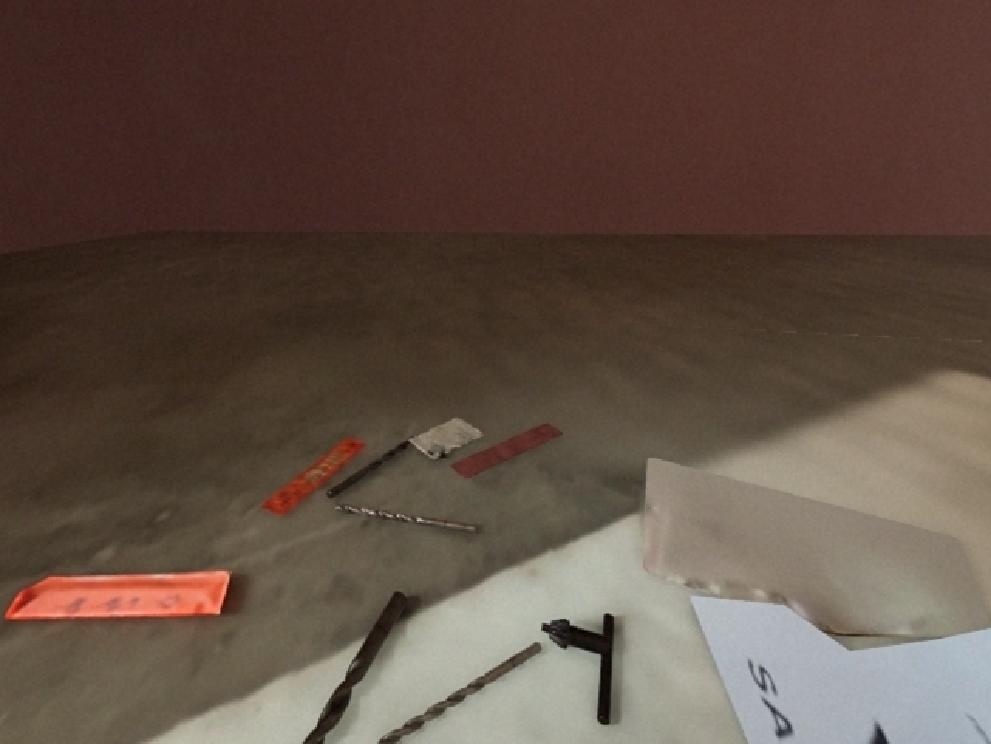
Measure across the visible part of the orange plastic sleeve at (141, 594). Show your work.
Actual span ≈ 12.8 cm
Opposite edges: (15, 599), (225, 591)
Span in pixels = √((225 − 15)² + (599 − 591)²) = 210 px
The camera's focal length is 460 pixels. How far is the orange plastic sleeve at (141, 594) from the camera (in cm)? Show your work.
Depth = focal length × actual span / span in pixels = 460 × 12.8 / 210 = 28.0 cm
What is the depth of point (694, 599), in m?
0.260
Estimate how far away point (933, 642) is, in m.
0.234
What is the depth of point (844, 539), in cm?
30.3
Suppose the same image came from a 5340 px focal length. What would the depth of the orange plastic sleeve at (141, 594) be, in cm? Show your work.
Depth = focal length × actual span / span in pixels = 5340 × 12.8 / 210 = 325.5 cm
